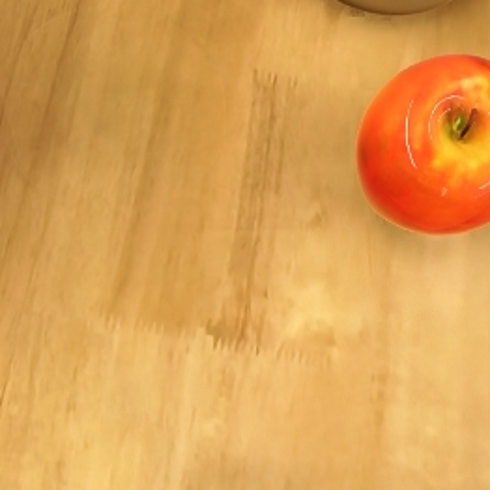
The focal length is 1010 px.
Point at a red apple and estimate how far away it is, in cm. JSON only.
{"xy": [457, 129], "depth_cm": 40.6}
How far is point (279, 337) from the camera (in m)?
0.45
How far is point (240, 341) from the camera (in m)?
0.45
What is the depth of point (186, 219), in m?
0.46
